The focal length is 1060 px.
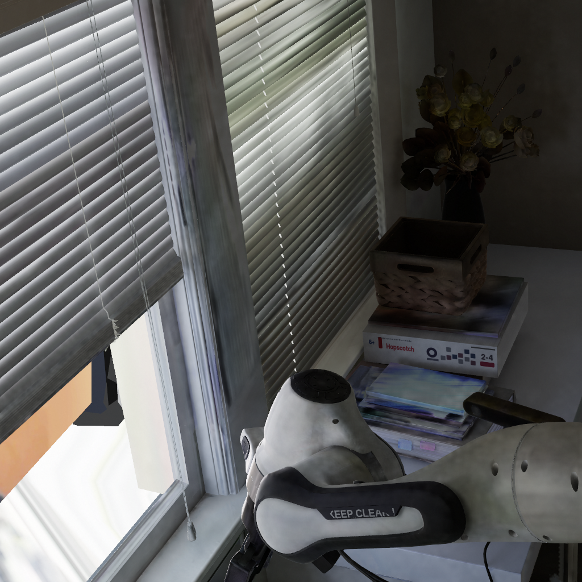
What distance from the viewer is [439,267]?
1.961 m

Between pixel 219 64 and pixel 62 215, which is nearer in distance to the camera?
pixel 62 215

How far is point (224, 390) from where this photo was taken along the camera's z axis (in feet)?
5.247

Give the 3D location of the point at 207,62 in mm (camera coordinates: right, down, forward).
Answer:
(-114, -311, 1444)

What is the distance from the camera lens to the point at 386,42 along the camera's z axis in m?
2.091

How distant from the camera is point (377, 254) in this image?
2.009m

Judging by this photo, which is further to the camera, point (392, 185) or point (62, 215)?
point (392, 185)

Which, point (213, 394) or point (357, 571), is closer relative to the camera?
point (213, 394)

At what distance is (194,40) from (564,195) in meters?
1.291

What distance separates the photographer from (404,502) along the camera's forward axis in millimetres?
990

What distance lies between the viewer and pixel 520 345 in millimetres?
2130

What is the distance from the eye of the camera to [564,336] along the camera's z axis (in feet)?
7.031

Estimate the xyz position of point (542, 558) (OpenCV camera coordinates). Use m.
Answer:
(0.451, 0.480, 1.904)

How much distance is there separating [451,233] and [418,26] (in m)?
0.500

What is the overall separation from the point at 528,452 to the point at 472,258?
3.587 feet

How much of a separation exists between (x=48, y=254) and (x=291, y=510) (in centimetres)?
40.7

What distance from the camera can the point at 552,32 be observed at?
89.85 inches
